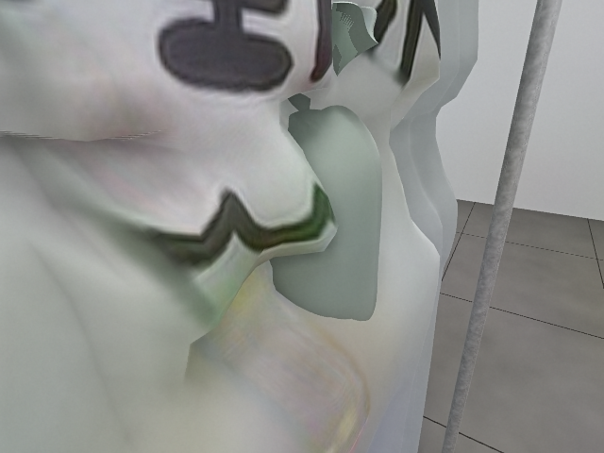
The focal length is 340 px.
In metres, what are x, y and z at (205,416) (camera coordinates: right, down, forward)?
(-0.038, 0.075, 0.135)

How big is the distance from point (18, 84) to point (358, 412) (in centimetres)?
22.0

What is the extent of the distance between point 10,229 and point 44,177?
17mm

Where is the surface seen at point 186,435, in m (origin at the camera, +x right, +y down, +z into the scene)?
(-0.043, 0.078, 0.128)

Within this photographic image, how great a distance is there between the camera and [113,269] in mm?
94

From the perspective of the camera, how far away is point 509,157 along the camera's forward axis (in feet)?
1.114

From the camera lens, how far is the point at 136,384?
0.109 metres

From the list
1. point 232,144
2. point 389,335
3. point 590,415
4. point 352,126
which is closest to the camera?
point 232,144

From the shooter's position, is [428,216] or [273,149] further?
[428,216]

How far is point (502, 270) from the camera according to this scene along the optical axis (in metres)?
1.602

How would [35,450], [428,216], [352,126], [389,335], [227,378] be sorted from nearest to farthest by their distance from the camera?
1. [35,450]
2. [227,378]
3. [352,126]
4. [389,335]
5. [428,216]

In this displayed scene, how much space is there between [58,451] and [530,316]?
5.204ft

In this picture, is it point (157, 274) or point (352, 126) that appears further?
point (352, 126)

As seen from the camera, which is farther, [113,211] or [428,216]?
[428,216]

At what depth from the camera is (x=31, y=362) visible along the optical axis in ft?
0.253

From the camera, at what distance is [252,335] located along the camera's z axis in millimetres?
165

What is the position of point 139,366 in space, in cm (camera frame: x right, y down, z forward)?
(-5.0, 4.3, 10.6)

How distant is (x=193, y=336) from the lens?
4.54 inches

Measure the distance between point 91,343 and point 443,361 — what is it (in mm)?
1266

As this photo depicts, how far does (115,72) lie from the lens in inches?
3.22

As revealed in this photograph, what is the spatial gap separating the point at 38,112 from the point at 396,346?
25.3 centimetres

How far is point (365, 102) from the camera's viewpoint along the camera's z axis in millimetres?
214

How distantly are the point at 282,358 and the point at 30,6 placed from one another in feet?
0.519
